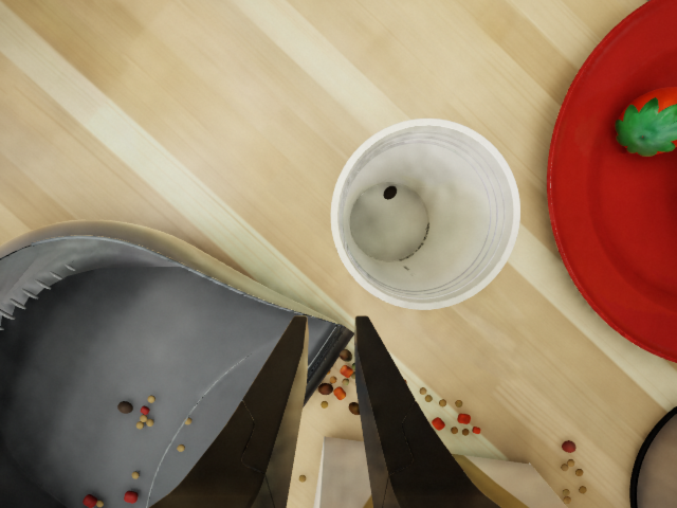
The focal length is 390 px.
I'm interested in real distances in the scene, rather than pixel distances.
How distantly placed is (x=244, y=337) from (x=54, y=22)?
25.0cm

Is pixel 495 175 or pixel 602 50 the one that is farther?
pixel 602 50

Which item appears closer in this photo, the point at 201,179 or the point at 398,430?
the point at 398,430

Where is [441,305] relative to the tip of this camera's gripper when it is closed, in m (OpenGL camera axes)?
(0.046, 0.002, -0.039)

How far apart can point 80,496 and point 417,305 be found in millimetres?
289

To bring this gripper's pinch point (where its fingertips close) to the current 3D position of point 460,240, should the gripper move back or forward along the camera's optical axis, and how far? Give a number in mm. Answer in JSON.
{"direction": "forward", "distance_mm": 85}

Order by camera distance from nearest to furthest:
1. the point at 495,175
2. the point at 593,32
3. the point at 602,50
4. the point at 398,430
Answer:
the point at 398,430
the point at 495,175
the point at 602,50
the point at 593,32

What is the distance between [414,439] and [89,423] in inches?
11.06

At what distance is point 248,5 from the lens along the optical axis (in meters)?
0.269

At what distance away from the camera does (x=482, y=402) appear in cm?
28.8

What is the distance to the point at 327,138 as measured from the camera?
0.902ft

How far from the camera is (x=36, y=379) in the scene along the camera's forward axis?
0.276 m

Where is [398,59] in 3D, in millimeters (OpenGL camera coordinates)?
(41, 135, -273)

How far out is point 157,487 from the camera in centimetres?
27.5

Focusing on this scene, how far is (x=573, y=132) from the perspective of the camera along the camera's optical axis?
259 mm

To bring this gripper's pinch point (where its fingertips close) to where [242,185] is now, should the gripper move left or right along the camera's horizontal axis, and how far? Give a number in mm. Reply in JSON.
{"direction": "left", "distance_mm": 65}

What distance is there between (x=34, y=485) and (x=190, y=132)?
274 millimetres

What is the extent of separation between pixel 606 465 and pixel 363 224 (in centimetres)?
25.5

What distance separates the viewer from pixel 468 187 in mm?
199

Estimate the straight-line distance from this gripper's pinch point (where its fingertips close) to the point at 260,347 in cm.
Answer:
16.1

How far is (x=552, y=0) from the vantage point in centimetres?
27.3

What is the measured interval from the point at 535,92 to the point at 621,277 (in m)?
0.141

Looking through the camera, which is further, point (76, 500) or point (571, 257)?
point (76, 500)

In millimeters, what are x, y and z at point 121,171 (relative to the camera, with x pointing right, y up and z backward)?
(-151, 57, -273)

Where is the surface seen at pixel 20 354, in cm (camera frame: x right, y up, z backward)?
(-22.3, -7.0, -27.6)

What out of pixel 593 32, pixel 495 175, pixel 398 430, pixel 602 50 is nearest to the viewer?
pixel 398 430

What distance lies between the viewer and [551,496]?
0.252 m
